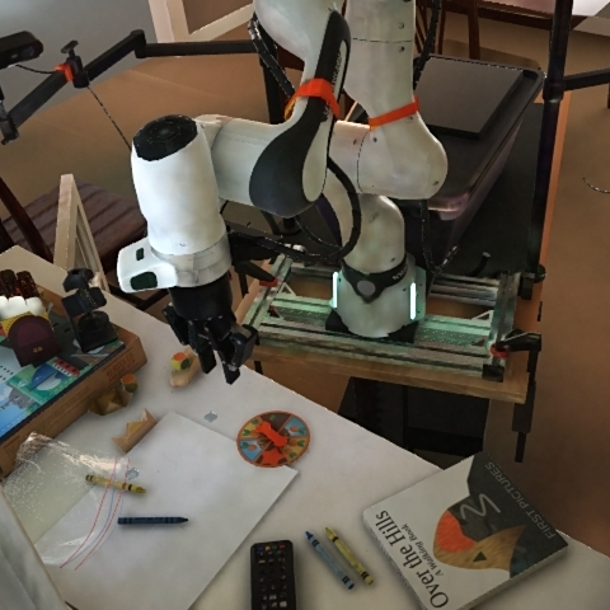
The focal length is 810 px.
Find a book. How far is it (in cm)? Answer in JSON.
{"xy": [477, 514], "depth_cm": 94.9}
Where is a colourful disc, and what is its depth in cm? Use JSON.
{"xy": [280, 446], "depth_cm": 105.2}
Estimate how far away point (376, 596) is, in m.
0.893
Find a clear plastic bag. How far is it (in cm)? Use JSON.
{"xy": [62, 521], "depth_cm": 93.7}
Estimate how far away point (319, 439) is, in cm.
106.9
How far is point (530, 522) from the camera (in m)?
0.935
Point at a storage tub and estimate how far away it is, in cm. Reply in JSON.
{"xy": [473, 165], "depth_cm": 160.3}
